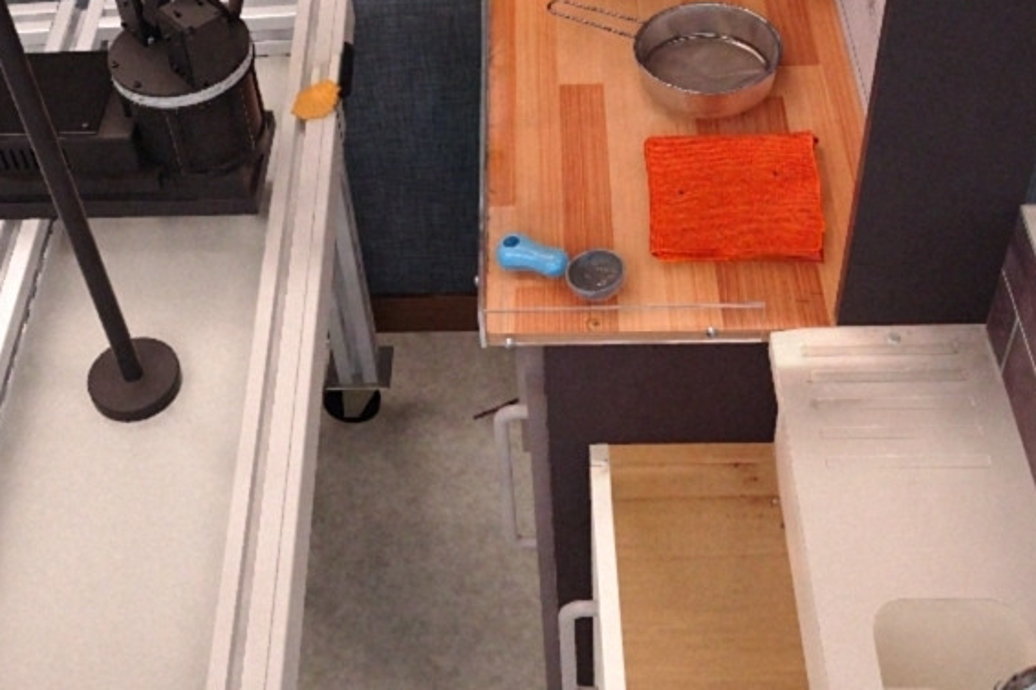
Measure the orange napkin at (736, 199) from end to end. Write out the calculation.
Real size ≈ 10.6 cm
Opposite edges: (650, 203), (821, 196)
Size in pixels = √((821 − 650)² + (203 − 196)²) = 171 px
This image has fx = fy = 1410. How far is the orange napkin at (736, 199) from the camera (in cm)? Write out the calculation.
Depth = focal length × real size ÷ size in pixels = 1410 × 10.6 ÷ 171 = 87.4 cm
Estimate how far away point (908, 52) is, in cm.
67.8
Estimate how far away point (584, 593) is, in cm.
106.1
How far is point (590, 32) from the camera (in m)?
1.040
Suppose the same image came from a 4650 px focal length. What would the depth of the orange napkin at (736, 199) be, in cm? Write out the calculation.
Depth = focal length × real size ÷ size in pixels = 4650 × 10.6 ÷ 171 = 288.2 cm
